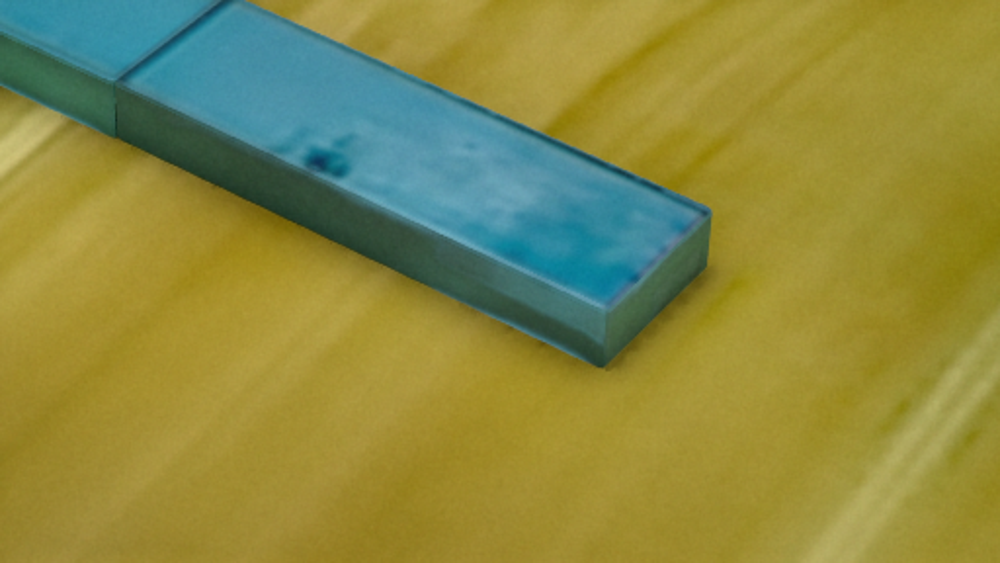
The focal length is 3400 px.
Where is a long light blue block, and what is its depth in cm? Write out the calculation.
Position in the image: (258, 110)
Opposite edges: (144, 58), (675, 297)
Span in pixels = sqrt((675 - 144)^2 + (297 - 58)^2) = 582 px
Actual span: about 9.0 cm
Depth = focal length * actual span / span in pixels = 3400 * 9.0 / 582 = 52.6 cm
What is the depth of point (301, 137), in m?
0.498
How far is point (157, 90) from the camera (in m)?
0.505
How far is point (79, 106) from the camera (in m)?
0.514
